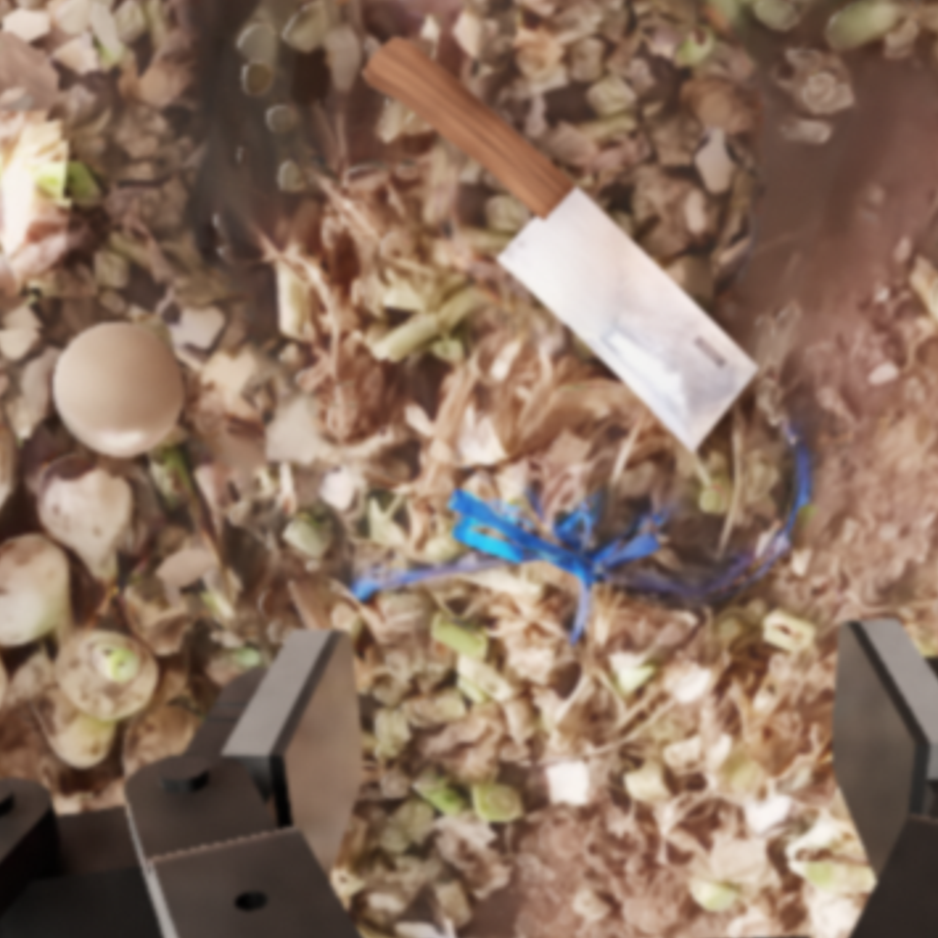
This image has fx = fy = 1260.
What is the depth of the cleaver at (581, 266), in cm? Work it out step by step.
Actual span ≈ 22.7 cm
Endpoints: (370, 58), (726, 409)
Apparent span = √((726 - 370)² + (409 - 58)²) = 500 px
Depth = focal length × actual span / apparent span = 1260 × 22.7 / 500 = 57.2 cm
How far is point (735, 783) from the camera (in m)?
0.631
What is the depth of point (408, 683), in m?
0.643
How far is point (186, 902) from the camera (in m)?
0.085
